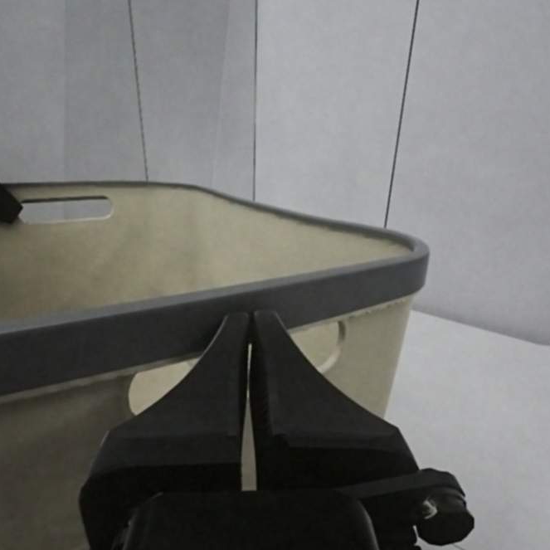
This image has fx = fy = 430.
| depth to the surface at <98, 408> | 4.6 inches |
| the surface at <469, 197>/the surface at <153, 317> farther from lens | The surface at <469, 197> |
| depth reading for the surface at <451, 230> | 38.5 inches |
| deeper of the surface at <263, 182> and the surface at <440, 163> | The surface at <263, 182> |
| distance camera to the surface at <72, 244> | 16.8 inches |
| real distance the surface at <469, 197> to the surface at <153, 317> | 37.7 inches |
